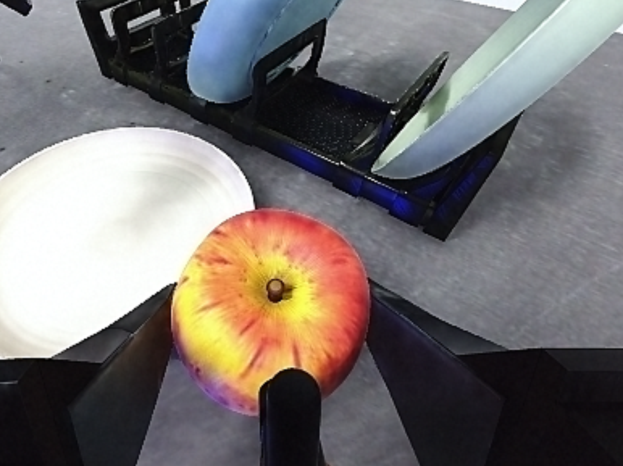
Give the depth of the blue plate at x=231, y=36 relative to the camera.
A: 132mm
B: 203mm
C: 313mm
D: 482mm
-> B: 203mm
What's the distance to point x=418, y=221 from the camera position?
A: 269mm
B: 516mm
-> A: 269mm
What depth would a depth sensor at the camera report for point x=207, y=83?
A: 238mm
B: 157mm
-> A: 238mm
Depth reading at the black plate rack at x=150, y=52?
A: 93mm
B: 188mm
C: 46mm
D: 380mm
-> D: 380mm
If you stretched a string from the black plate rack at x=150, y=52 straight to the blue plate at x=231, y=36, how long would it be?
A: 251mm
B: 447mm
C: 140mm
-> A: 251mm
